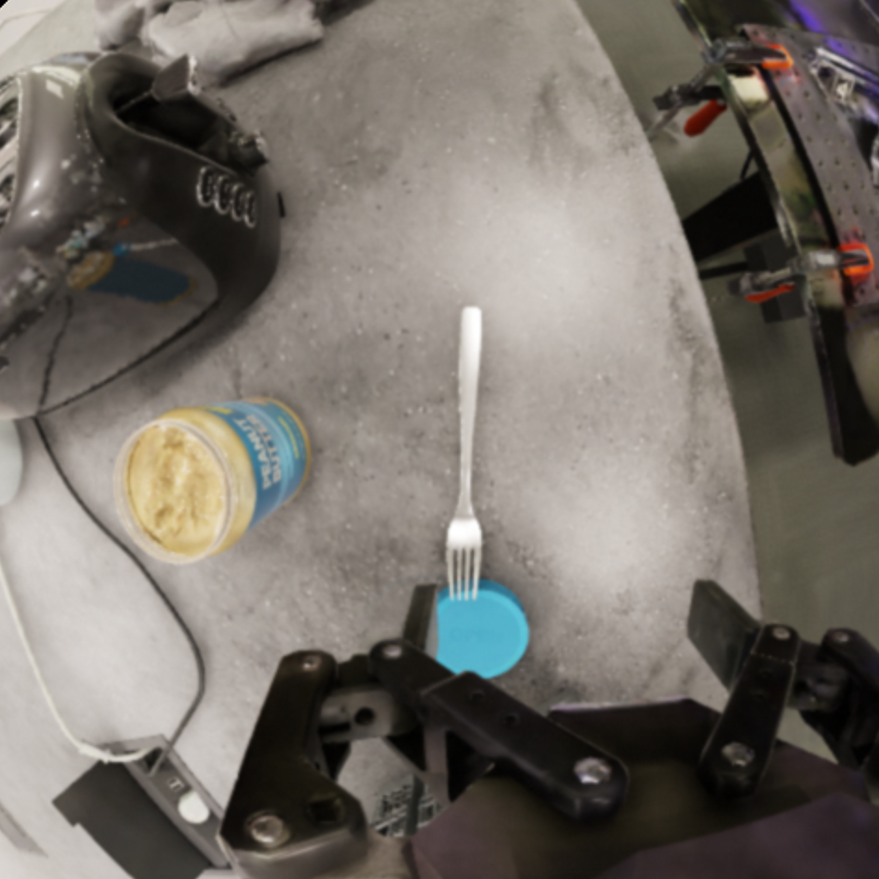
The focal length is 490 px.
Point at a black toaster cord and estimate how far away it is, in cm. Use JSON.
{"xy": [153, 757], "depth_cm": 37.6}
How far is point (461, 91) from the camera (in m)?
0.244
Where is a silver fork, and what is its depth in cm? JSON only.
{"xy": [458, 528], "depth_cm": 32.1}
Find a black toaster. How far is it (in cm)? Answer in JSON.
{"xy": [54, 290], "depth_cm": 12.8}
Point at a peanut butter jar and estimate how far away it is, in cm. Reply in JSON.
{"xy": [242, 459], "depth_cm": 20.2}
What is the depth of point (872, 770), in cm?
6.9
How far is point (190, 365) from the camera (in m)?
0.281
